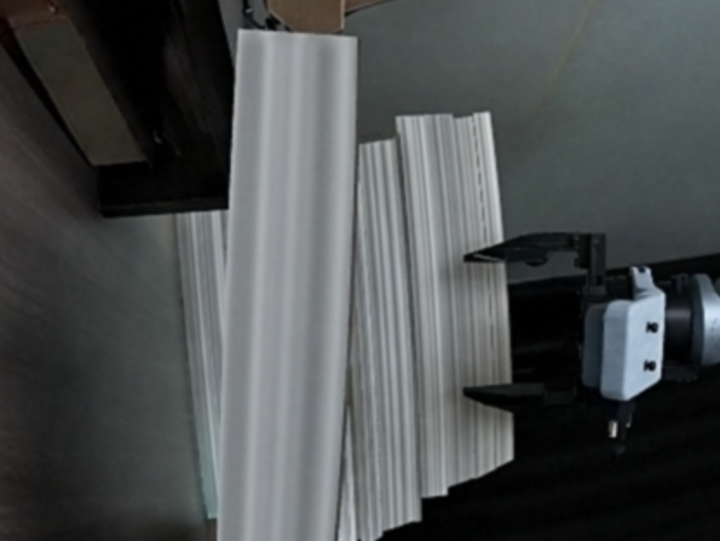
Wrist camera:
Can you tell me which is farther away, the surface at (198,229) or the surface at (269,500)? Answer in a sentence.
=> Between the surface at (198,229) and the surface at (269,500), the object deeper in the scene is the surface at (198,229).
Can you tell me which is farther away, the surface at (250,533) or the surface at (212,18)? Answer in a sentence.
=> Between the surface at (250,533) and the surface at (212,18), the object deeper in the scene is the surface at (212,18).
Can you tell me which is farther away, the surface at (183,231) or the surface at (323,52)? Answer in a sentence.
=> Between the surface at (183,231) and the surface at (323,52), the object deeper in the scene is the surface at (183,231).
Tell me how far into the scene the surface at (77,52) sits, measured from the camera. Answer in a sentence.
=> The estimated depth of the surface at (77,52) from the camera is 182 mm.
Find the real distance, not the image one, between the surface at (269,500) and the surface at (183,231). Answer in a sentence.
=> The direct distance between the surface at (269,500) and the surface at (183,231) works out to 375 mm.
